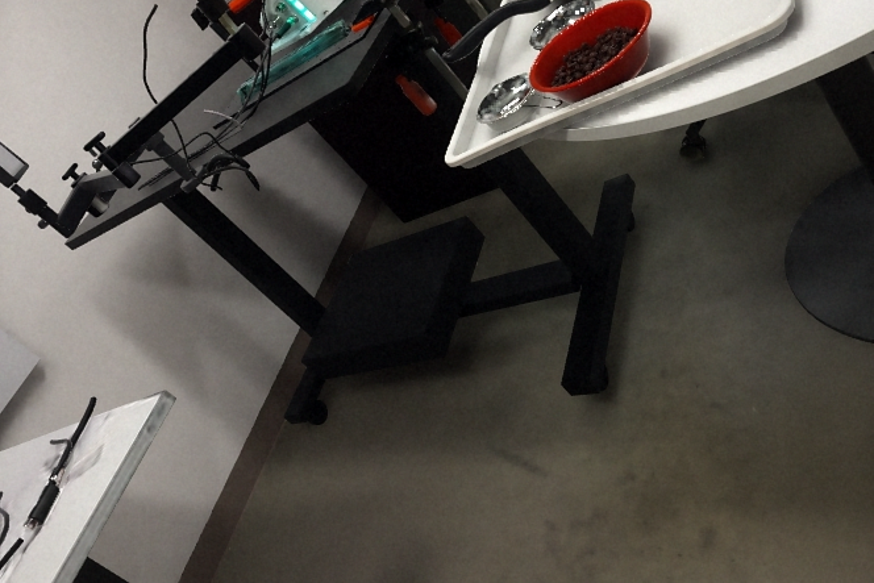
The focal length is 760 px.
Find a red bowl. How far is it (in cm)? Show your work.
Pixel: (599, 80)
Edges: (531, 85), (648, 27)
Size in pixels = √((648 − 531)² + (85 − 27)²) = 131 px
Physical size ≈ 15.1 cm
Distance from the camera = focal length × physical size ÷ size in pixels = 760 × 15.1 ÷ 131 = 87.6 cm
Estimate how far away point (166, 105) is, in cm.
91.9
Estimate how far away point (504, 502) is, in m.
1.56
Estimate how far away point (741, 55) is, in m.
0.81
